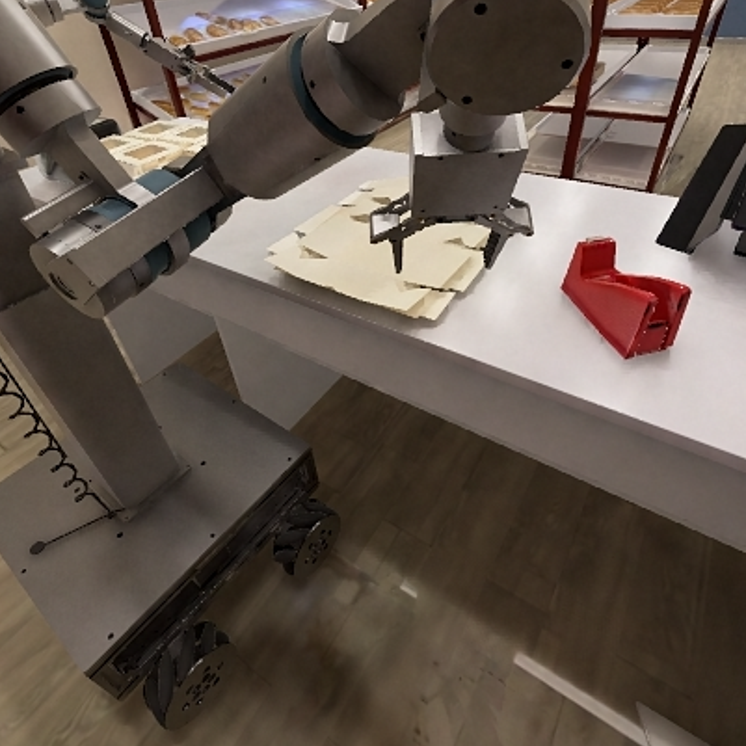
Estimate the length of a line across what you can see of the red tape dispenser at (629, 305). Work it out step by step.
Actual span ≈ 16.9 cm
Opposite edges: (569, 267), (676, 335)
Span in pixels = √((676 − 569)² + (335 − 267)²) = 127 px
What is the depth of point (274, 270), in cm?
83.9
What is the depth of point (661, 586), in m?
1.18
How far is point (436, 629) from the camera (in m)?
1.14
